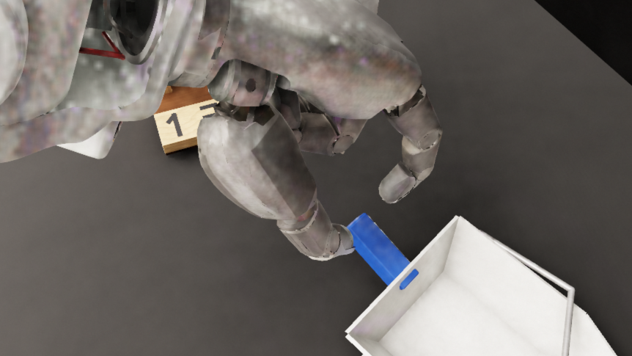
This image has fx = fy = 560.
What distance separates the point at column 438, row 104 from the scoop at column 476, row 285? 6.2 inches
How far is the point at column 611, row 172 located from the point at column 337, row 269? 8.7 inches
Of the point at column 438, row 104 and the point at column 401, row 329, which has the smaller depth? the point at column 401, row 329
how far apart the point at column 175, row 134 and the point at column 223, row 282 4.5 inches
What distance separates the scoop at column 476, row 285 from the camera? 14.1 inches
